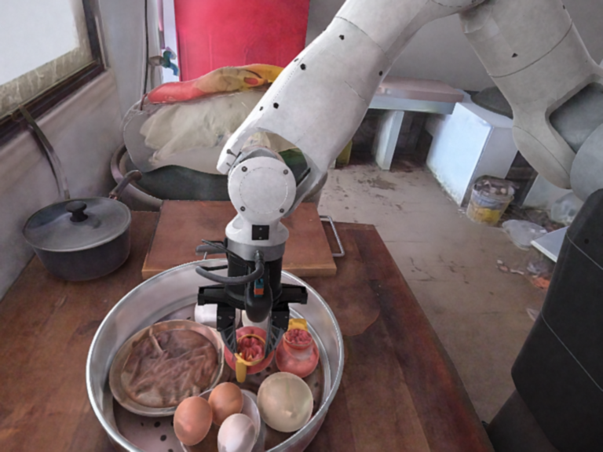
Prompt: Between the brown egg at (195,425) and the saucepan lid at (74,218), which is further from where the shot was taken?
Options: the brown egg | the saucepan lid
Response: the saucepan lid

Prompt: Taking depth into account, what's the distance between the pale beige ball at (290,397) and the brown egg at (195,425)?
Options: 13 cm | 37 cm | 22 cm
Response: 13 cm

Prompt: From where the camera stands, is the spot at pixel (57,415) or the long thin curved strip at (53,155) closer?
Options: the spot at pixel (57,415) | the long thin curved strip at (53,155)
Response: the spot at pixel (57,415)

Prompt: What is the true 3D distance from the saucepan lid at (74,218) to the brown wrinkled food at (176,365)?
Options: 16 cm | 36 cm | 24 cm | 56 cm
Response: 36 cm

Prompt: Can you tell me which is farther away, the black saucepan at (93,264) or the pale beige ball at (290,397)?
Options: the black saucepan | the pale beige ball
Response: the black saucepan

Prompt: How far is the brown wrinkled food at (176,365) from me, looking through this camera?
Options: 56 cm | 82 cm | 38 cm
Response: 56 cm

